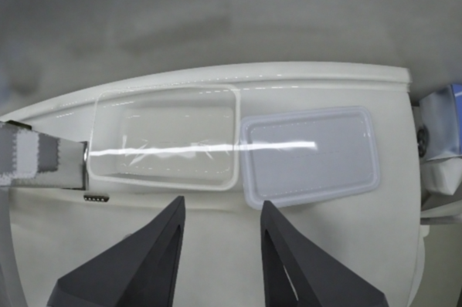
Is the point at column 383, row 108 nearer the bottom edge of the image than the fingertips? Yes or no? No.
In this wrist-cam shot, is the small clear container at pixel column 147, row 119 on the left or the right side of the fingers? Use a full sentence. The small clear container at pixel column 147, row 119 lies to the gripper's left.
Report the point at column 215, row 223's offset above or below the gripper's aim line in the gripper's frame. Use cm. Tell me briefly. You'd move 17.9 cm down.
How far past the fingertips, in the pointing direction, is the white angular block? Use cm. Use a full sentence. The remaining forward travel before the fingers are even with the white angular block is 9.5 cm.
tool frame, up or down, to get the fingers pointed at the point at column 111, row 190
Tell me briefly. It's down.
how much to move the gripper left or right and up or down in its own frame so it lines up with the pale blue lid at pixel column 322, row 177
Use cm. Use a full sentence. It's 8.7 cm to the right and 3.4 cm down in the gripper's frame.
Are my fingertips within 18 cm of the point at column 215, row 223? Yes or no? no
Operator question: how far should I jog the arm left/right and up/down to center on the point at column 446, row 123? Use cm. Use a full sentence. In its own frame, the gripper should go toward the point at column 446, row 123 by 33.1 cm to the right and 0.5 cm up.
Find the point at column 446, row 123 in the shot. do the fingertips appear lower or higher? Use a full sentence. In the shot, the fingertips appear lower than the point at column 446, row 123.
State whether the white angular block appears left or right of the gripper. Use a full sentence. The white angular block is positioned to the gripper's right.
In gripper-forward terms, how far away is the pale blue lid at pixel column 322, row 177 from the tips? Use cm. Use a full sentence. The forward distance from the fingertips along the approach axis to the pale blue lid at pixel column 322, row 177 is 6.9 cm.
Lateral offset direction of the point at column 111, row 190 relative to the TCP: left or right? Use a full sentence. To reach the point at column 111, row 190, the hand has to go left.
